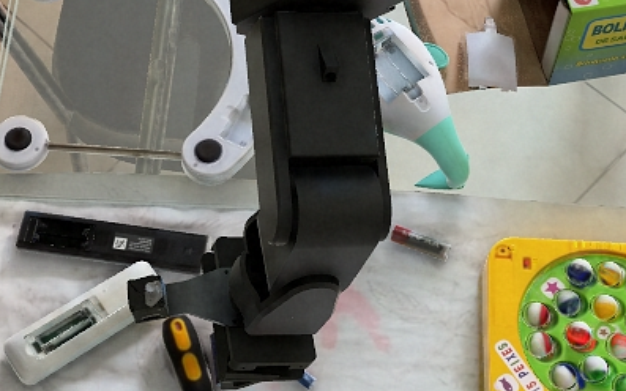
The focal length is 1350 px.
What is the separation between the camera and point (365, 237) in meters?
0.871

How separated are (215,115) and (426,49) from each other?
0.631ft

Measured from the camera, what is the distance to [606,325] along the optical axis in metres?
1.086

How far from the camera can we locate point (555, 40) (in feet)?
3.870

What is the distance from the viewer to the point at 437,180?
1.167 meters

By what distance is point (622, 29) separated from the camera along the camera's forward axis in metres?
1.167

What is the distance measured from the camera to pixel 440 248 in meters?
1.130

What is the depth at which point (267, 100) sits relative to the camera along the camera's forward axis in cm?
87.0

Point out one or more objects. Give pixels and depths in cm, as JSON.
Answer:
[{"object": "green cardboard box", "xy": [618, 3], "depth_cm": 113.5}, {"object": "slim black remote", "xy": [137, 248], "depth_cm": 112.5}, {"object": "white remote", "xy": [90, 320], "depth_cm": 109.2}]

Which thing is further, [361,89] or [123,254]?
[123,254]

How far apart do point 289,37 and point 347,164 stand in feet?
0.303

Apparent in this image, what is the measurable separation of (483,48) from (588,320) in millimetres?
274

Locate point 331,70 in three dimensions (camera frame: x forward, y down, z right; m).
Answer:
(0.870, -0.081, 0.012)

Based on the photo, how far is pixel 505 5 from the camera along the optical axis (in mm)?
1261

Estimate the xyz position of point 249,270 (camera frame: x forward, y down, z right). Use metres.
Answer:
(0.945, 0.053, -0.044)

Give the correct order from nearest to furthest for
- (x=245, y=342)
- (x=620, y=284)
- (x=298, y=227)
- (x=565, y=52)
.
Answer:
(x=298, y=227)
(x=245, y=342)
(x=620, y=284)
(x=565, y=52)

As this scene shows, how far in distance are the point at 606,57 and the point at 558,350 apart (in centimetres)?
28.3

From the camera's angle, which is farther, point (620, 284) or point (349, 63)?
point (620, 284)
